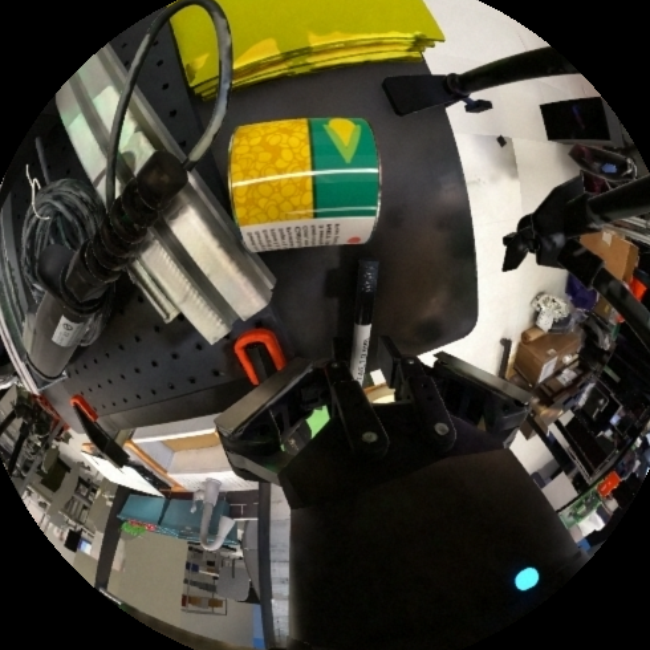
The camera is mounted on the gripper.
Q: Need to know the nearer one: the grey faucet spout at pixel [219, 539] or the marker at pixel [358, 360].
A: the marker
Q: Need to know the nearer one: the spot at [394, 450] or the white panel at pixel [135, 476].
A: the spot at [394, 450]
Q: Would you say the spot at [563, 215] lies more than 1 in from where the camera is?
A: yes
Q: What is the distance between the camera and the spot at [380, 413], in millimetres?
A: I'd estimate 92 mm.
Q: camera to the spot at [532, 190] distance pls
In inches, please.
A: Estimated at 29.6 in.
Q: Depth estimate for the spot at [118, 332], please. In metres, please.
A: I'd say 0.149 m.
